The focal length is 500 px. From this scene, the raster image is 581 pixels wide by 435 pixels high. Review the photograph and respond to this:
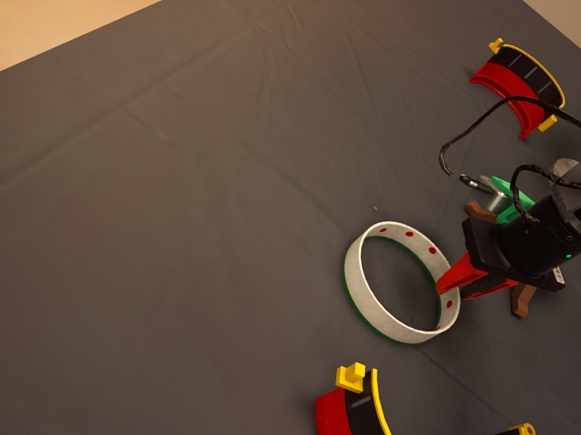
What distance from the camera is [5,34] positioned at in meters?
1.661

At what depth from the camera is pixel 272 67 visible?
0.650 m

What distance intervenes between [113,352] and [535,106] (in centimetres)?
83.8

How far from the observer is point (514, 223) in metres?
0.450

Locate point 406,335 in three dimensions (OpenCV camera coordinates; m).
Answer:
(0.113, 0.115, 0.482)

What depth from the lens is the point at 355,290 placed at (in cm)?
48.9

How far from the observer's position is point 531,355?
58.1 cm

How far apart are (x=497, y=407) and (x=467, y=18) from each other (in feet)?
2.839

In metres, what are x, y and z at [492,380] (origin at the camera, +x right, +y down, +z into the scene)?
(0.215, 0.174, 0.530)

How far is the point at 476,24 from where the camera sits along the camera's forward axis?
1.087 metres

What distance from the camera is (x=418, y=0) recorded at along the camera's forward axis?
1.006 m

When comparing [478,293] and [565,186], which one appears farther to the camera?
[478,293]

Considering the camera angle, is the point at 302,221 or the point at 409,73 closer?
the point at 302,221

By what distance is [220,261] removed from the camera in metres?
0.452

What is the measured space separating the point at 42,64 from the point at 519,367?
596 millimetres

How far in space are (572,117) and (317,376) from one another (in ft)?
0.938

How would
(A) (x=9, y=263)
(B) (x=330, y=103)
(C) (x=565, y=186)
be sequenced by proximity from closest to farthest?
(A) (x=9, y=263) → (C) (x=565, y=186) → (B) (x=330, y=103)
